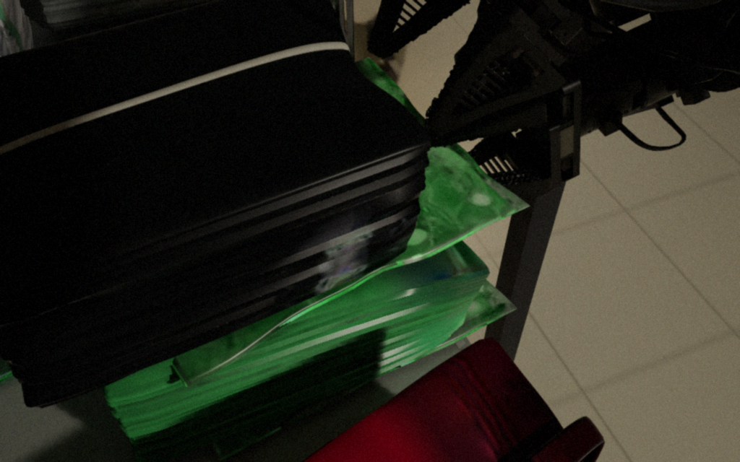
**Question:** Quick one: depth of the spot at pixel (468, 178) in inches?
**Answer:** Looks like 19.7 inches.

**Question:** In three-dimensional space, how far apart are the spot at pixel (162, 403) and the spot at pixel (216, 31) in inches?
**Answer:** Looks like 8.8 inches.

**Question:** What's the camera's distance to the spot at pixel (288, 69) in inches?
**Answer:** 16.6 inches, roughly.

